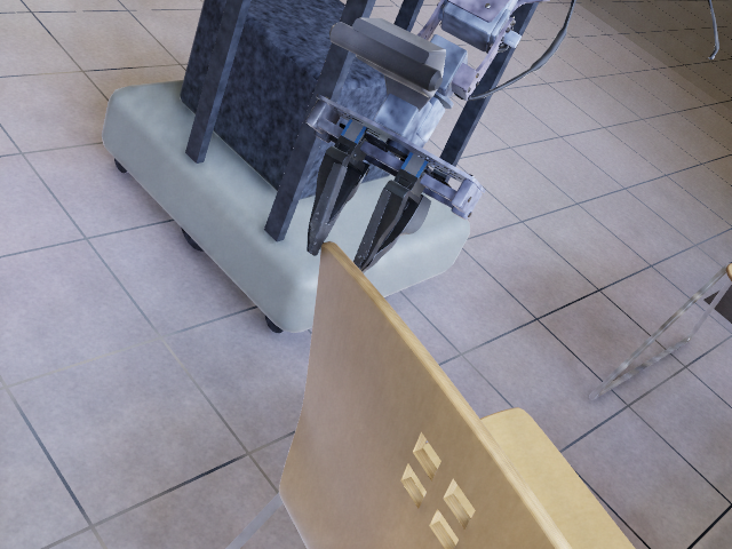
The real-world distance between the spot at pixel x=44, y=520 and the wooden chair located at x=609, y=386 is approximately 1.3 m.
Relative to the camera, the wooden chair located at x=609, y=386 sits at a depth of 2.0 m.
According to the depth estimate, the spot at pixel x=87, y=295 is 1.6 m from the camera.
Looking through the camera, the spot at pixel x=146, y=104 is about 1.8 m away.
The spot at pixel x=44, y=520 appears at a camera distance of 1.3 m.
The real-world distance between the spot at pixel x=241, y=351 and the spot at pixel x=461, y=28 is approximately 1.1 m.
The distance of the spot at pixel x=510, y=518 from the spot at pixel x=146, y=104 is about 1.5 m.
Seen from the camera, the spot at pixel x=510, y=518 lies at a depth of 0.5 m.
